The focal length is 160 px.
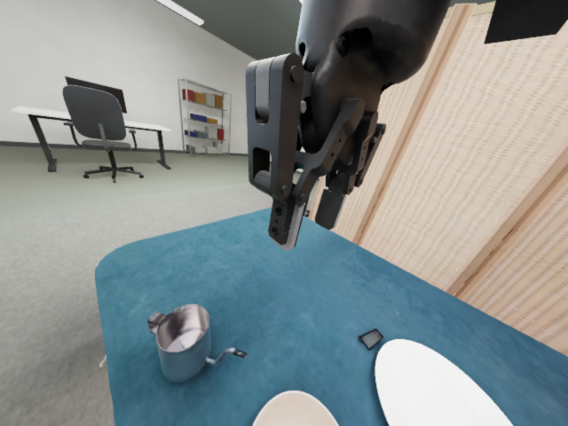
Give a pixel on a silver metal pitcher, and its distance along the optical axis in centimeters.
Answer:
(184, 357), 22.0 centimeters

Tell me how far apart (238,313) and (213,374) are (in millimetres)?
98

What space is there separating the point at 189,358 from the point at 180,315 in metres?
0.066

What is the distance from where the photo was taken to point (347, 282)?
0.479 m

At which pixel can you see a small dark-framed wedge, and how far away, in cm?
(372, 337), 34.2 cm

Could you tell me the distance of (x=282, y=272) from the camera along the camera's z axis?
1.546 ft

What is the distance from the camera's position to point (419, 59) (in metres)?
0.082

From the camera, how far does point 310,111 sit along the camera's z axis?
0.096 meters

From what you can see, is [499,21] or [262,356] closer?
[499,21]

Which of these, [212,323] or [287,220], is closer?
[287,220]

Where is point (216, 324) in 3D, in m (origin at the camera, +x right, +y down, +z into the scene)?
(-0.130, 0.216, 0.320)

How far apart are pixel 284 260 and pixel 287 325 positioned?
193 millimetres

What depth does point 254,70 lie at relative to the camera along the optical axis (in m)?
0.069

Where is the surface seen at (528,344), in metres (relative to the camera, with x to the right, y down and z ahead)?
(0.599, 0.323, 0.403)

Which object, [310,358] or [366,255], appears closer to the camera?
[310,358]

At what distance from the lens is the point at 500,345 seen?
388 mm

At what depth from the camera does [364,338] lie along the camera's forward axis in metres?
0.343

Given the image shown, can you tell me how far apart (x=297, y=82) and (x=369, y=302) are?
0.514m

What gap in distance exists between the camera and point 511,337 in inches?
16.25
